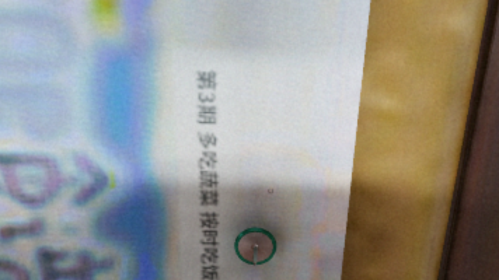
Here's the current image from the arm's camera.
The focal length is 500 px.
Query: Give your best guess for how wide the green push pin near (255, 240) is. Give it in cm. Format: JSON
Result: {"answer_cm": 1.1}
